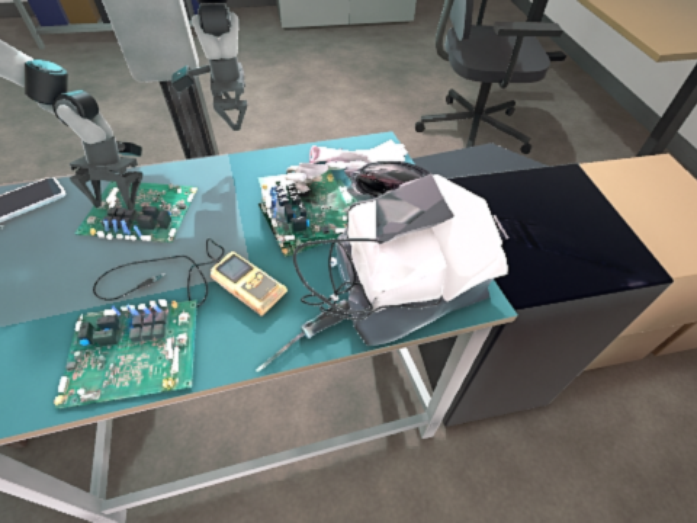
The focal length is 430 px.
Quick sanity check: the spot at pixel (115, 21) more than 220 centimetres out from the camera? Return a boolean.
False
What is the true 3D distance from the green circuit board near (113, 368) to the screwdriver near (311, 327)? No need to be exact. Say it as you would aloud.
Thirty-three centimetres
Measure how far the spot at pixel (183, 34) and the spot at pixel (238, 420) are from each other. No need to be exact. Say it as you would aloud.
One hundred thirteen centimetres
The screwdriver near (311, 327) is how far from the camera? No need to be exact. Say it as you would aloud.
Seventy-four centimetres
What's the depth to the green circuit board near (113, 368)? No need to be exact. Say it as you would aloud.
Seventy-two centimetres
